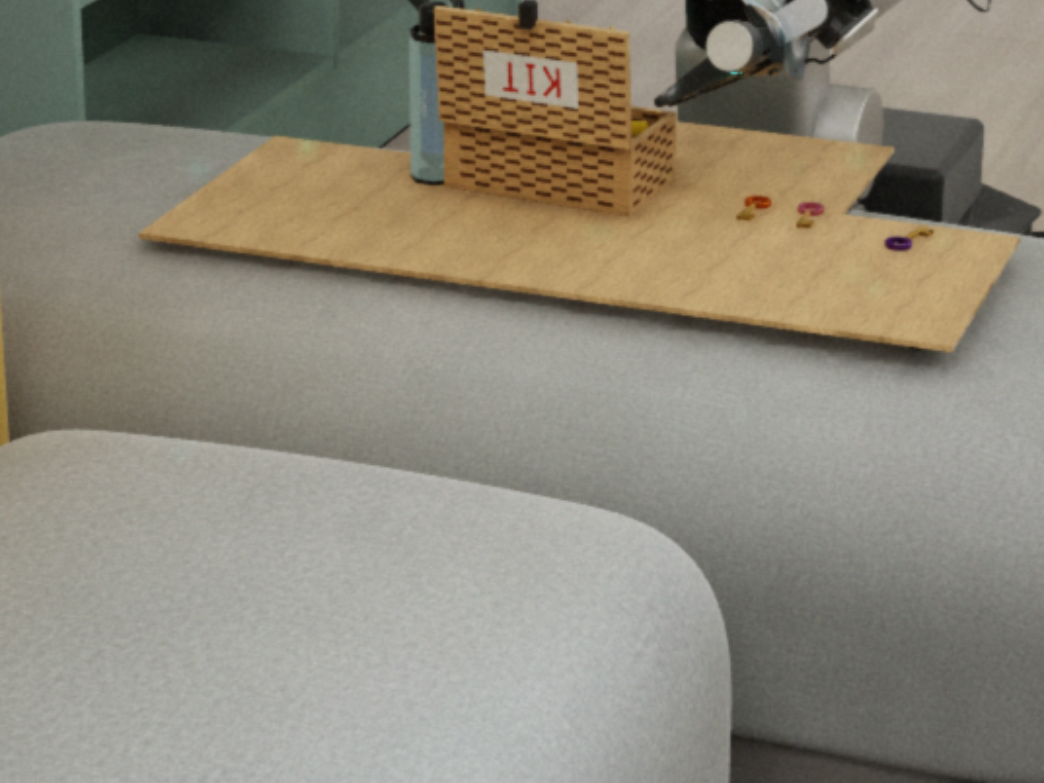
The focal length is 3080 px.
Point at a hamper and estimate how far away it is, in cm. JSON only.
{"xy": [567, 135], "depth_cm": 253.1}
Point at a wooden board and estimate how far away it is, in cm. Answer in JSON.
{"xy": [343, 209], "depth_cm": 255.6}
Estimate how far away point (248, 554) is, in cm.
201.1
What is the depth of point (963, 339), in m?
2.355
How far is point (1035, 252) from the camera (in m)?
2.553
